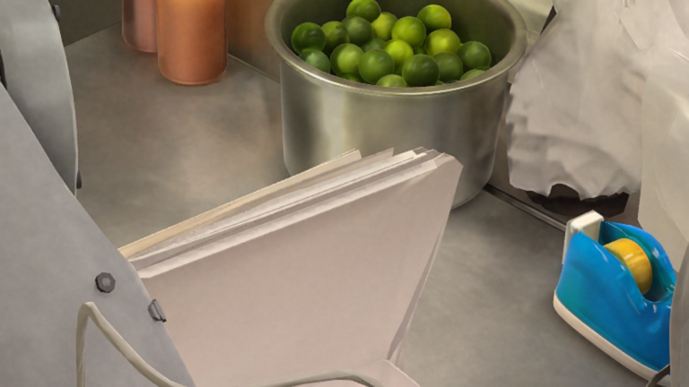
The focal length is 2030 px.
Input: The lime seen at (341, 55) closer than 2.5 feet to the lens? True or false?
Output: False
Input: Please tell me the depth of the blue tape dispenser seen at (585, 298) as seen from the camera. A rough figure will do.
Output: ~4 feet
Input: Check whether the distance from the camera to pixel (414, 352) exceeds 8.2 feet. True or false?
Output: False
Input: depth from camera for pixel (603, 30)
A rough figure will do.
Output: ~4 feet
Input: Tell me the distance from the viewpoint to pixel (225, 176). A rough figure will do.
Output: ~5 feet
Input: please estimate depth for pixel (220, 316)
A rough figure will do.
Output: ~3 feet
